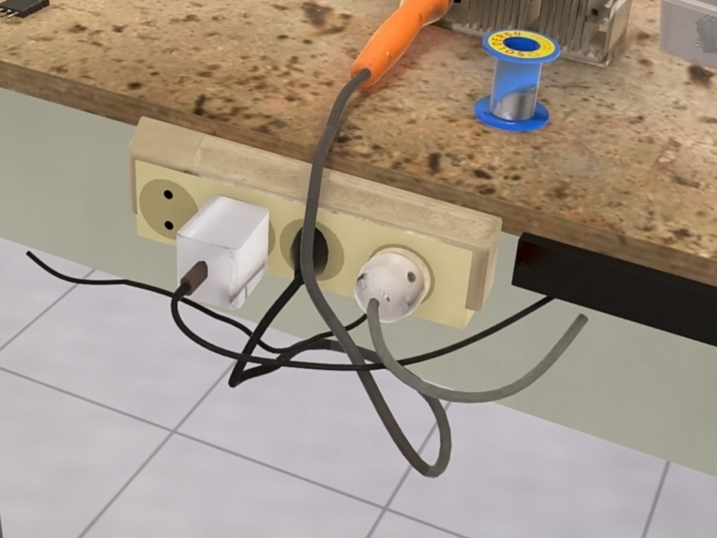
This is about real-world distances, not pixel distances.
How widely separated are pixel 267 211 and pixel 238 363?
7.7 cm

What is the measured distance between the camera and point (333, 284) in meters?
0.626

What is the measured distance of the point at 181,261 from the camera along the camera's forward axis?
0.597 meters

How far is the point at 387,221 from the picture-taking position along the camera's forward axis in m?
0.594

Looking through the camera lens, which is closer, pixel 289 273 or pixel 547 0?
pixel 289 273

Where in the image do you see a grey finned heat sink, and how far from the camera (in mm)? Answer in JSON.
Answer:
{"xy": [578, 38], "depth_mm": 749}

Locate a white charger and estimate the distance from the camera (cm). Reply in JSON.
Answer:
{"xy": [238, 236], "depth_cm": 59.1}

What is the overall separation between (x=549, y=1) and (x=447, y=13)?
78 millimetres

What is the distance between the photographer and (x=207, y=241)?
58.5cm

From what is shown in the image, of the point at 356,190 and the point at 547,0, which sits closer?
the point at 356,190

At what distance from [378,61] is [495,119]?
2.94 inches

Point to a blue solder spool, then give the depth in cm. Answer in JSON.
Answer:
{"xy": [514, 81], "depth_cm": 65.3}

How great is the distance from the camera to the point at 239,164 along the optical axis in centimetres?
63.0

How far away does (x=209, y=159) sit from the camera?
0.632 m

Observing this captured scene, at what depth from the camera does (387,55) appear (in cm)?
68.9

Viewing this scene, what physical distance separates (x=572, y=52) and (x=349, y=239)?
0.226 m

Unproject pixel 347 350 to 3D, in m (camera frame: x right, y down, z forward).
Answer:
(-0.005, 0.039, 0.586)

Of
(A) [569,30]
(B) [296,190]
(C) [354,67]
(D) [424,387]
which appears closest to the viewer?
(D) [424,387]

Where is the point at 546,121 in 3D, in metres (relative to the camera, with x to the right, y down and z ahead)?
(0.103, -0.081, 0.668)

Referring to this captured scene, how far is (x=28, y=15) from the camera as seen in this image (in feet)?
2.445
